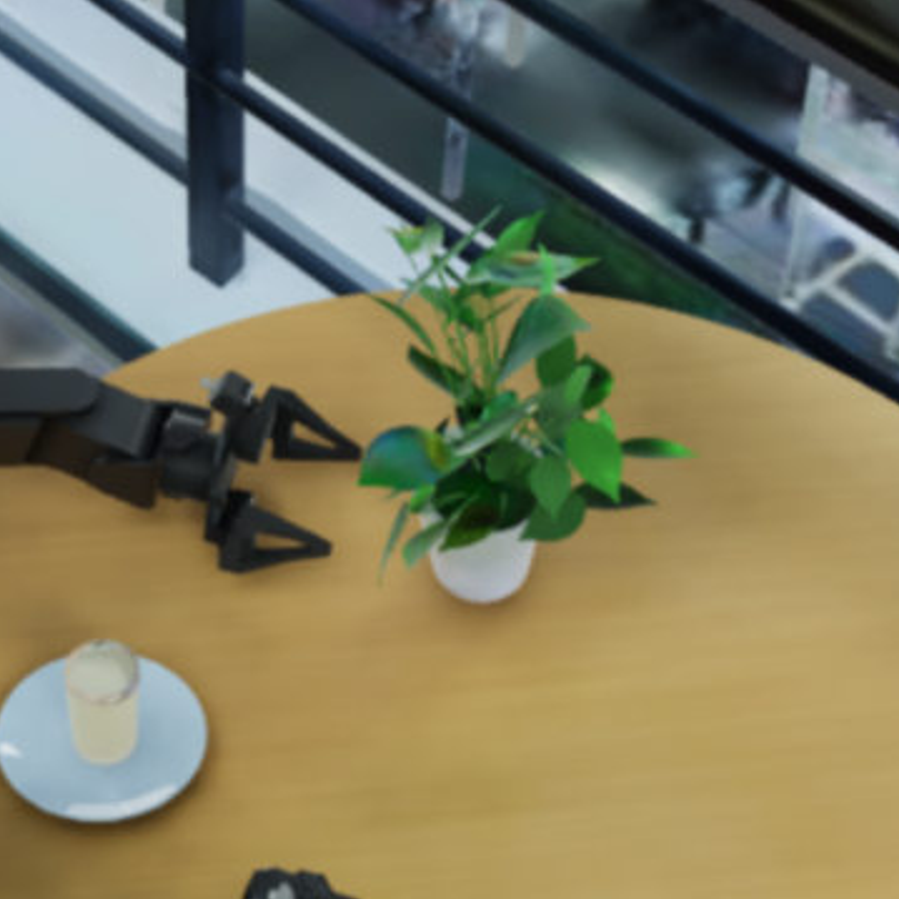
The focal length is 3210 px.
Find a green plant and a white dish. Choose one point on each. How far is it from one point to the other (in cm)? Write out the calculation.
Green plant: at (494, 482), depth ~ 244.5 cm
White dish: at (33, 762), depth ~ 238.9 cm
Offset across the image ~ 40.1 cm
Depth offset = 244.5 - 238.9 = 5.6 cm
Total distance = sqrt(offset across the image**2 + depth offset**2) = sqrt(40.1**2 + 5.6**2) = 40.5 cm
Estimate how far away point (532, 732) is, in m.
2.44
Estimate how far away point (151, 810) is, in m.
2.37
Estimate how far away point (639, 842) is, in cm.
237.3
